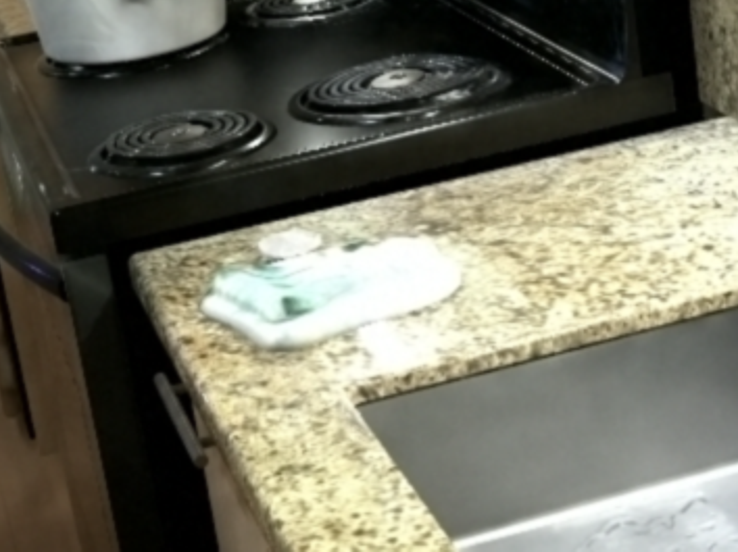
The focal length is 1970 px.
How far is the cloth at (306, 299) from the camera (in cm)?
160.9
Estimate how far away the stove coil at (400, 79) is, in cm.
202.6
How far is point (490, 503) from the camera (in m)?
1.519
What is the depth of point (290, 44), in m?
2.285
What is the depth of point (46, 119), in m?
2.123
